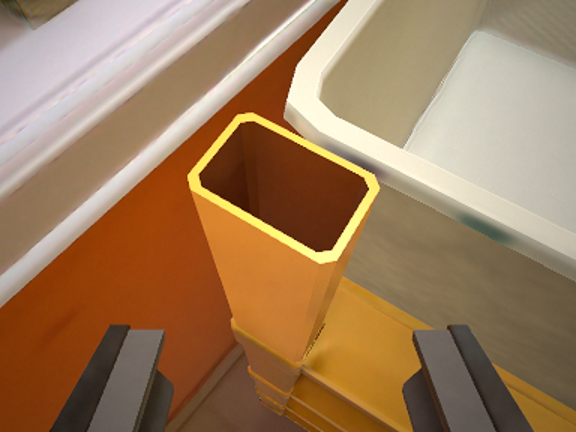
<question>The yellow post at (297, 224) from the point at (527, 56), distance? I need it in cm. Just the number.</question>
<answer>23.7</answer>
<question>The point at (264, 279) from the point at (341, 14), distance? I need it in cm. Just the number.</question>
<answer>7.0</answer>
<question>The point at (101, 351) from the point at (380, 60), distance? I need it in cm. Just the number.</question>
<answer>11.5</answer>
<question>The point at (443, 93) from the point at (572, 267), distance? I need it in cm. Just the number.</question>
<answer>20.0</answer>
